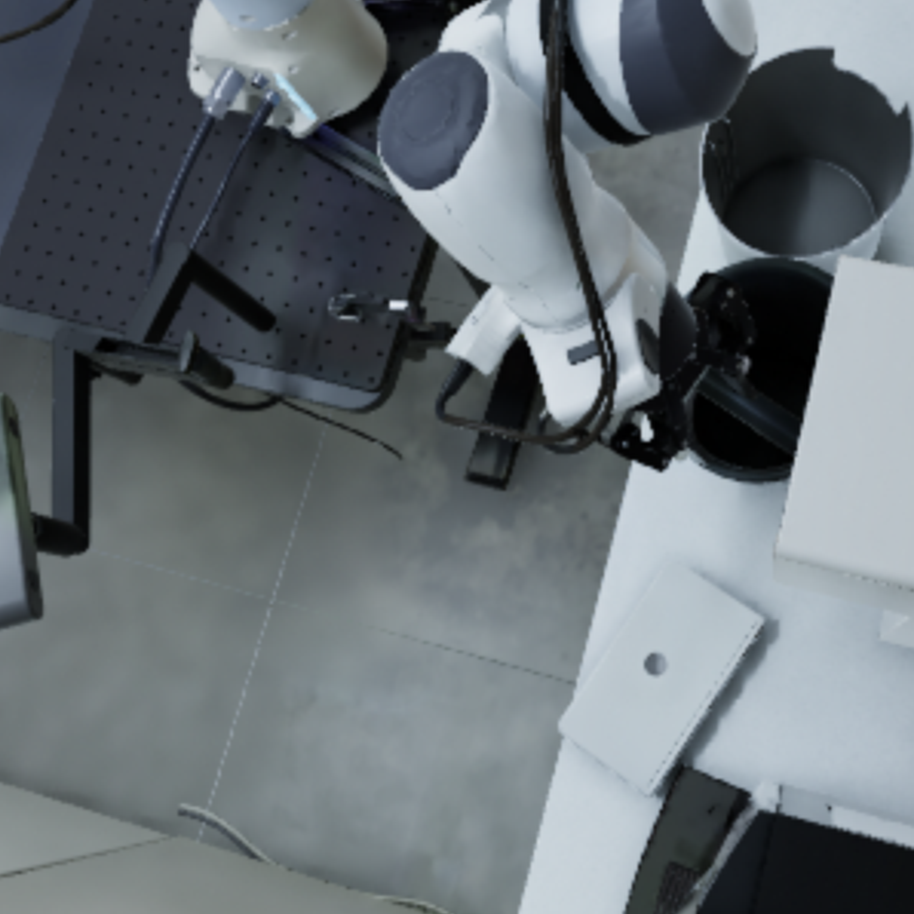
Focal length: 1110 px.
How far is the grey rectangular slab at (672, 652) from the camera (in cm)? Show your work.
Physical size ≈ 17.2 cm
Edge pixels: (601, 760), (715, 589)
Size in pixels = √((715 - 601)² + (760 - 589)²) = 206 px
Distance from the camera = focal length · physical size / size in pixels = 1110 · 17.2 / 206 = 92.7 cm
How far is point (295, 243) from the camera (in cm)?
120.6
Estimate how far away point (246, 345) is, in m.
1.187
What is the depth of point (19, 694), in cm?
195.8
